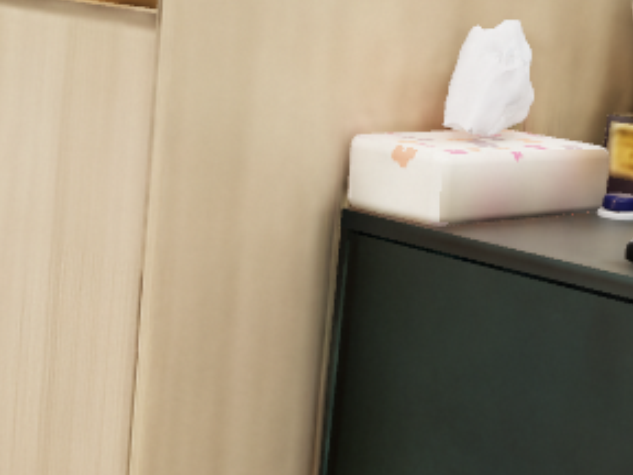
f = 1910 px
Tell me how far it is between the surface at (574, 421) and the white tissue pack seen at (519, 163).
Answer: around 22 cm
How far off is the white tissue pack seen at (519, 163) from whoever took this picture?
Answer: around 144 cm
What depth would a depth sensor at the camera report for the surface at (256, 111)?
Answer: around 137 cm
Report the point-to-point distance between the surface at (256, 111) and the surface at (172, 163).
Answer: around 8 cm
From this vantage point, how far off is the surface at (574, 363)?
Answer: around 130 cm
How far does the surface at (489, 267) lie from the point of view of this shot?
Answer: around 136 cm
